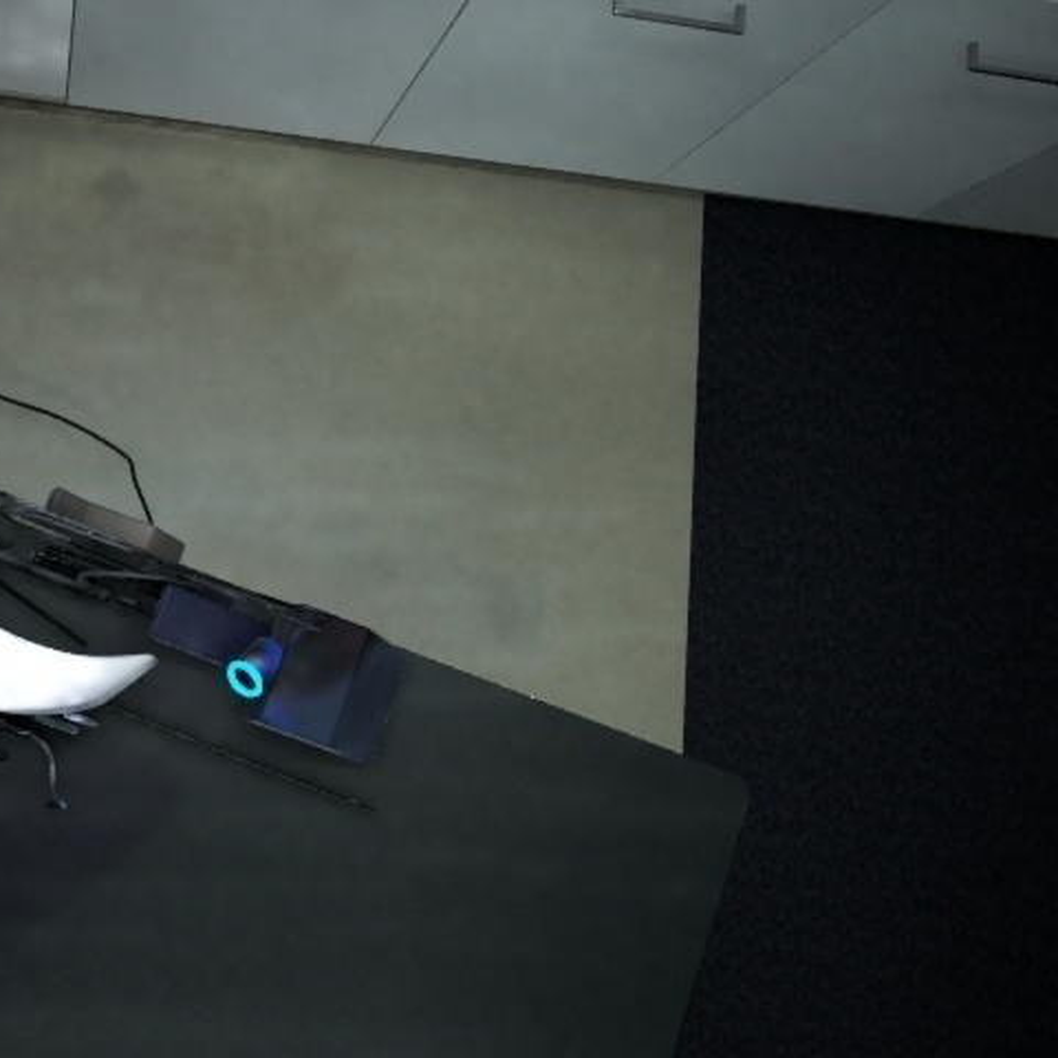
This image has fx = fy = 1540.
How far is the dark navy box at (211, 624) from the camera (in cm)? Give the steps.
Real size ≈ 4.9 cm
Edges: (199, 656), (220, 604)
Apparent size = √((220 - 199)² + (656 - 604)²) = 56 px
Distance = focal length · real size / apparent size = 1540 · 4.9 / 56 = 134.8 cm
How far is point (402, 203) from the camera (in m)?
2.503
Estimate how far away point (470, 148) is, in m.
2.395
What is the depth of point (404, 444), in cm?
247.0
